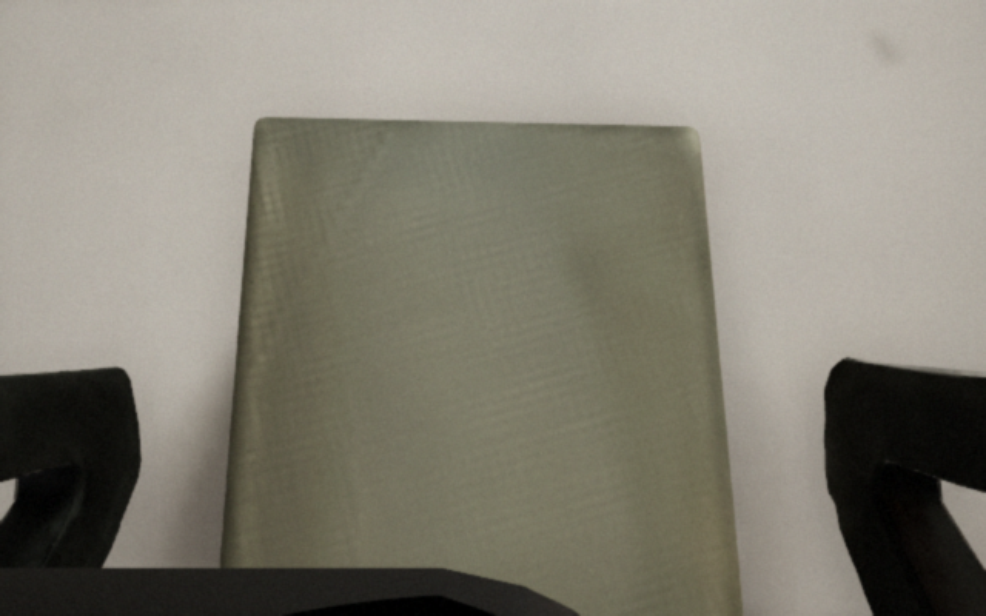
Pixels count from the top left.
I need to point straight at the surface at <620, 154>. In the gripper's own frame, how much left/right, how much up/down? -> 0.016 m to the right and 0.030 m up.
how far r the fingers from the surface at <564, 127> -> 0.036 m.
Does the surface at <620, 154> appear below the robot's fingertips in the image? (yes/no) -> No.
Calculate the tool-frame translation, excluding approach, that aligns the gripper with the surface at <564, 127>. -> 0.010 m to the right and 0.033 m up.
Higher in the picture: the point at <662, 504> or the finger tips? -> The finger tips.
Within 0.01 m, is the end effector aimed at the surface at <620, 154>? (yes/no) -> No.
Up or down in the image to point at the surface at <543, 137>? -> Up.
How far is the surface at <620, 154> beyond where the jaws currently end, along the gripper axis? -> 0.006 m.
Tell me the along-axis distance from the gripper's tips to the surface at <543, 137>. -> 0.008 m.
